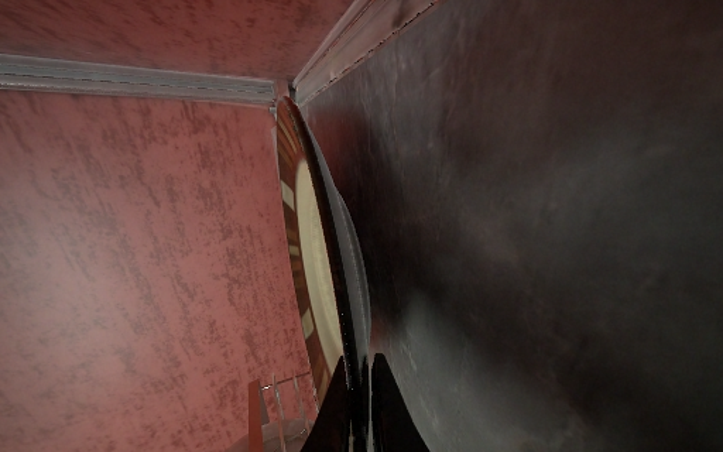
What distance separates point x=631, y=247 from the wire dish rack at x=254, y=444? No need to be exact. Reply in plain English.
Answer: Close to 34 centimetres.
What distance separates point x=40, y=195 from point x=257, y=252? No need to be exact. Reply in plain English.
Answer: Close to 30 centimetres.
What distance separates point x=218, y=246 from point x=461, y=184? No need to be exact. Reply in plain English.
Answer: Close to 48 centimetres.
